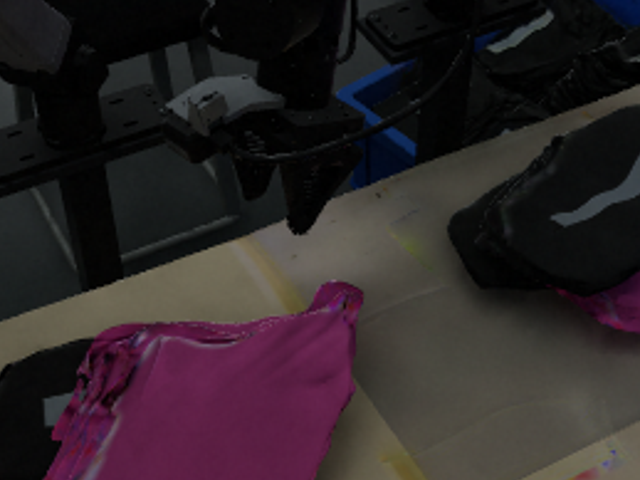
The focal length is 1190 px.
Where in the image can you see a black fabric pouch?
(569, 33)

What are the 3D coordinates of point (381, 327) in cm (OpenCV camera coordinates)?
(5.5, 7.9, 106.6)

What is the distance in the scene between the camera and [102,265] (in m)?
1.342

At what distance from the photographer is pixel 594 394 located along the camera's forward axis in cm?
101.3

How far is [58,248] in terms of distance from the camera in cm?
216.7

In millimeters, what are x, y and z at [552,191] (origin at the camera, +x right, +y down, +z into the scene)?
(220, -45, 1129)

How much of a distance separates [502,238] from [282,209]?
1193 mm

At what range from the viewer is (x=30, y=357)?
3.285 ft

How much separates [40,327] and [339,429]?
0.944 feet

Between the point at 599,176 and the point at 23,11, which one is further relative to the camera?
the point at 599,176

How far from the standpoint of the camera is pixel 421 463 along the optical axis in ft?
3.163

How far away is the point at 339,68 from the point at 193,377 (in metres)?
1.651

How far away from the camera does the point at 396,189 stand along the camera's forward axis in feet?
3.914

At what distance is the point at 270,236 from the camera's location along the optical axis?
115.1 centimetres

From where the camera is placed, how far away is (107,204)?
4.216 feet

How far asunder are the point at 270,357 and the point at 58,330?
0.213 meters

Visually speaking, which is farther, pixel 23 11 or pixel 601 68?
pixel 601 68

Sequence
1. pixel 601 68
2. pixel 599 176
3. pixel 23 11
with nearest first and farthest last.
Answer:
pixel 23 11 → pixel 599 176 → pixel 601 68
